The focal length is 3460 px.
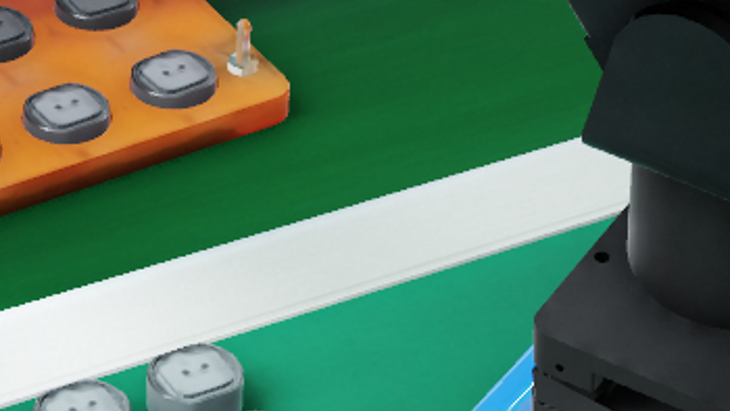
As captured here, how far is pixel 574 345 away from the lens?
2.734ft

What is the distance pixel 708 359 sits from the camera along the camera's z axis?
0.829 m

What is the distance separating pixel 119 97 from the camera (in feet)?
3.712

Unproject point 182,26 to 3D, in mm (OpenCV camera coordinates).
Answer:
(-62, -60, 1166)

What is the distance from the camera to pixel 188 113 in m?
1.126

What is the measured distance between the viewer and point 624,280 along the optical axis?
850 millimetres

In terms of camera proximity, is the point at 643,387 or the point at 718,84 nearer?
the point at 718,84

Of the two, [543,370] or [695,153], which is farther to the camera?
[543,370]

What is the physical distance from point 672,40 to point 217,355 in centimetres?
27.2

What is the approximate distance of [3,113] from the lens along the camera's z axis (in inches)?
44.13

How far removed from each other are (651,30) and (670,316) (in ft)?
0.306

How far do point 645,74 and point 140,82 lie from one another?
37.4cm

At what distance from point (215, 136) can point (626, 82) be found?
35.7 centimetres

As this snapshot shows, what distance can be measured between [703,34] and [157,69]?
1.298 ft

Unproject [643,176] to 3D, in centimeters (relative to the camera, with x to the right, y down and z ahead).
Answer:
(6.6, -0.7, 82.6)

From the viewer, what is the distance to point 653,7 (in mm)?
775

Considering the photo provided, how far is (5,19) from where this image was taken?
1155 mm

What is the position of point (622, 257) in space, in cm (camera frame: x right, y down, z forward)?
(6.4, 1.3, 85.6)

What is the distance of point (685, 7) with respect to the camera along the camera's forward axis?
2.526 feet

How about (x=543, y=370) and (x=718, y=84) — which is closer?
(x=718, y=84)

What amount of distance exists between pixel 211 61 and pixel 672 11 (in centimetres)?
39.9
